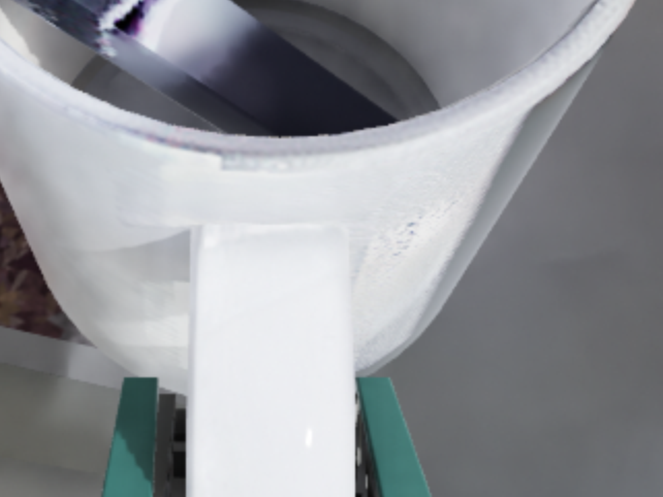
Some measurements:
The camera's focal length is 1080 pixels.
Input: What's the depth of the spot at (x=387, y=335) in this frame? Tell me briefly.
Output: Estimated at 16.7 centimeters.
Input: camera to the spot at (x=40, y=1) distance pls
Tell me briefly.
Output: Somewhere near 14.2 centimeters.
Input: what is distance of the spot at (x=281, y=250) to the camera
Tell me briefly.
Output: Estimated at 10.8 centimeters.
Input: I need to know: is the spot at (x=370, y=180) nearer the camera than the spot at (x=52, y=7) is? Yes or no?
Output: yes
